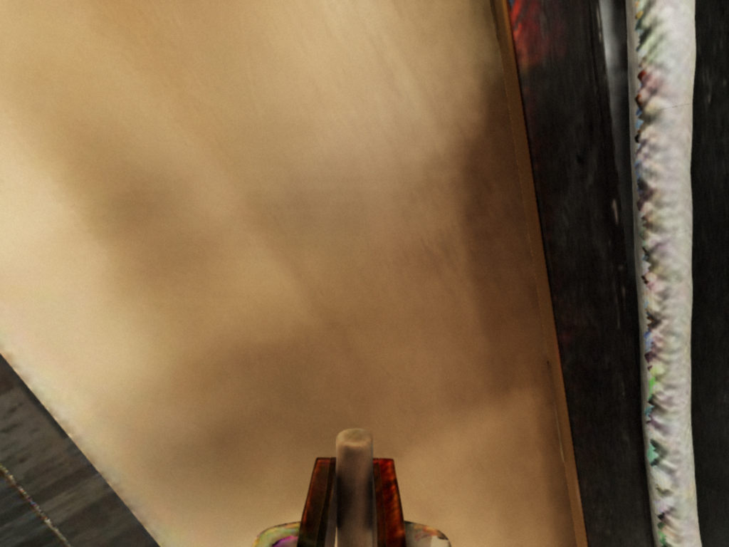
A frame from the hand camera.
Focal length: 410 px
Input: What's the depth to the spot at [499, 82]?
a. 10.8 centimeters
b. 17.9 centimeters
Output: b.
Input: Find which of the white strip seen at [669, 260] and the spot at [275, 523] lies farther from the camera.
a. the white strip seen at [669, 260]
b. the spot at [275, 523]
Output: b.
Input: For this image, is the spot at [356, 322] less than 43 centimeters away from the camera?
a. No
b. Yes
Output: b.
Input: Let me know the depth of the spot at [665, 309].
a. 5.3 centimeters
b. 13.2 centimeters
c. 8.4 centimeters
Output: b.
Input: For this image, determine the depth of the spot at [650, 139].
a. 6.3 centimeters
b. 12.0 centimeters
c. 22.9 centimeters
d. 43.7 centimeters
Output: b.
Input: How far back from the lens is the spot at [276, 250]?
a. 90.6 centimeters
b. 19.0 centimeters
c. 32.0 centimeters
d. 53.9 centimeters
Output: b.
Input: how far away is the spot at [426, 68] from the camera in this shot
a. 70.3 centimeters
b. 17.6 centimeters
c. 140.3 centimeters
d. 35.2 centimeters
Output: b.
